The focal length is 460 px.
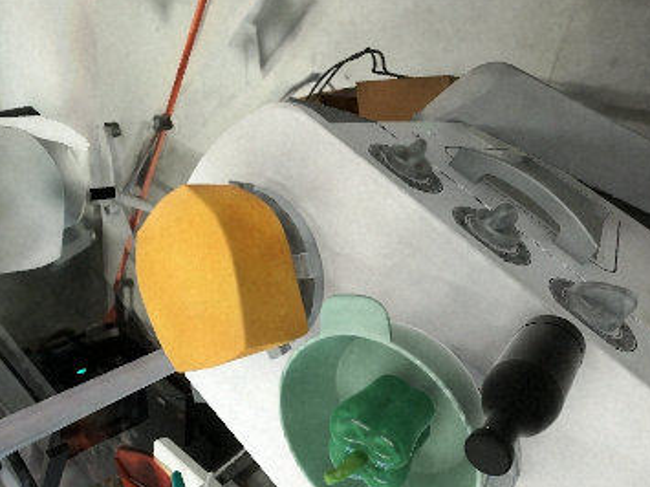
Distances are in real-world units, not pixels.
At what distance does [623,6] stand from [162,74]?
4.938 feet

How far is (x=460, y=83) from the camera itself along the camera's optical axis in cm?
48.9

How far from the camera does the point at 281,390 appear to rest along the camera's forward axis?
0.854 ft

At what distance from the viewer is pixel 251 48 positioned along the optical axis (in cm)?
151.0

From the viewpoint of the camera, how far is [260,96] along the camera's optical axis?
152.5cm

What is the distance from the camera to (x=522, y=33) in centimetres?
103.2

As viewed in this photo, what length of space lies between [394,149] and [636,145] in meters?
0.234

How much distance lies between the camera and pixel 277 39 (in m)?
1.441

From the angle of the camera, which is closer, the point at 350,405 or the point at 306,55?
the point at 350,405

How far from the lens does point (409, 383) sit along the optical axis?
25.9 centimetres

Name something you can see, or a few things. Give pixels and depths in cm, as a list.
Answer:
- yellow sponge [242,282]: 27.5 cm
- green bell pepper [368,434]: 21.6 cm
- black bottle [522,374]: 18.7 cm
- oven knob [491,224]: 28.6 cm

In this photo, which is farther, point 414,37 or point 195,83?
point 195,83

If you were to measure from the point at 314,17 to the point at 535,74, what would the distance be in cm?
64.1

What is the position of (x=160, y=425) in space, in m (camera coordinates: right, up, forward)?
(-0.526, -0.582, 1.420)

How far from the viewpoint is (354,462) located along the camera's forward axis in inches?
8.38

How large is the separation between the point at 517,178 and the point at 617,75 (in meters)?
0.787

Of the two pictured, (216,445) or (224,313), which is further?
(216,445)

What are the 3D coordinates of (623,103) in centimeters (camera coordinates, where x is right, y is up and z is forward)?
(59.2, 27.5, 94.3)
